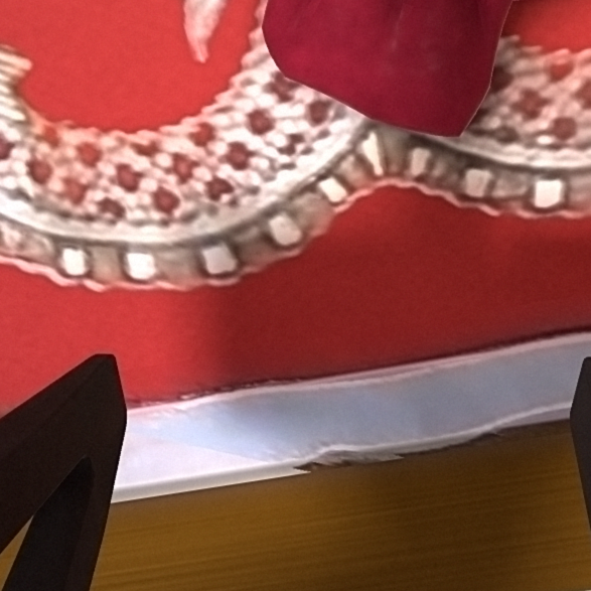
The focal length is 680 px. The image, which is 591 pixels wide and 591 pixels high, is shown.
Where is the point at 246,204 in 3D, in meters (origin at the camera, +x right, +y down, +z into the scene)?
(-0.013, -0.024, 0.182)

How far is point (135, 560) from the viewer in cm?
25.4

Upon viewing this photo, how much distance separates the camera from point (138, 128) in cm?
17.3

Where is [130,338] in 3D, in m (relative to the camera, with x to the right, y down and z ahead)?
(-0.047, 0.012, 0.206)

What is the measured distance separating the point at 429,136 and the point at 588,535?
0.155 metres

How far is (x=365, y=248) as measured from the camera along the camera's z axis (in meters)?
0.186

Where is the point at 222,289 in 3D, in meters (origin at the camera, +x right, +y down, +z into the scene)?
(-0.020, -0.002, 0.196)

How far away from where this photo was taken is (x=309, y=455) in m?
0.225

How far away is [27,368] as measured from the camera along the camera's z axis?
21.4cm

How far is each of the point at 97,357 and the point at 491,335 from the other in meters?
0.127

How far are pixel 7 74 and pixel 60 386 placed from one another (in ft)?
0.348

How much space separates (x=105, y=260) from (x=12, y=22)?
0.064m

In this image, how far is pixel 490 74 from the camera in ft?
0.495

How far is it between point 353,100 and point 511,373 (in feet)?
0.322

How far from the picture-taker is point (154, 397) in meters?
0.217

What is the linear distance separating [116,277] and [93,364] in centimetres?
9.8

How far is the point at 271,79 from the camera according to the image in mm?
164

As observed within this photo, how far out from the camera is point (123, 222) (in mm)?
187
